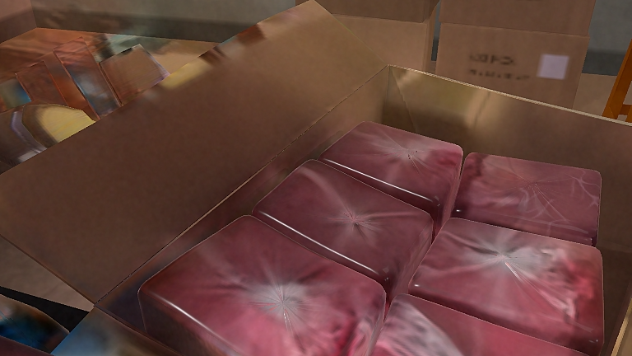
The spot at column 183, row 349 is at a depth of 47.7 cm.
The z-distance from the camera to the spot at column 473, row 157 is 71.4 cm.
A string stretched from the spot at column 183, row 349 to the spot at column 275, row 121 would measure 35.5 cm.
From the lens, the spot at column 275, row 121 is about 75.0 cm away.
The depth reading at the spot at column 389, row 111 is 96.5 cm.
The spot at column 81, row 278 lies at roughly 54.4 cm from the camera.
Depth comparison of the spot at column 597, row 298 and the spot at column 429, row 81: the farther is the spot at column 429, row 81.
